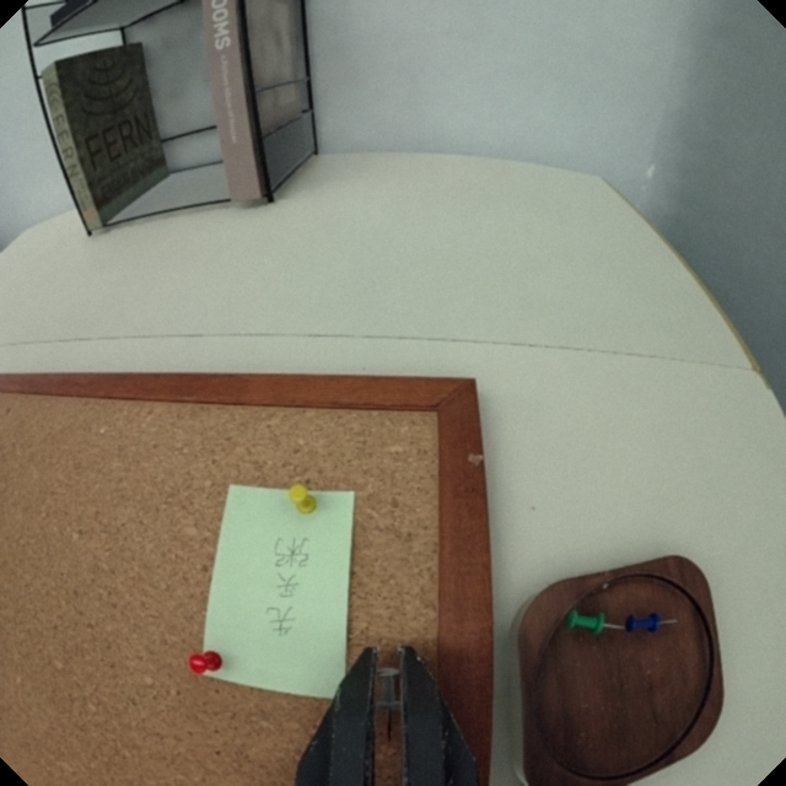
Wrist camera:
lateral correction for the green note at (x=264, y=607): Left
the dusty pink book at (x=233, y=98) left/right from fingers: 14.9 cm left
the dusty pink book at (x=233, y=98) approach depth from the gripper tips: 25.9 cm
Fingers up or down in cam image for the dusty pink book at (x=233, y=98): Up
tool tip to the green note at (x=264, y=607) along axis: 1.7 cm
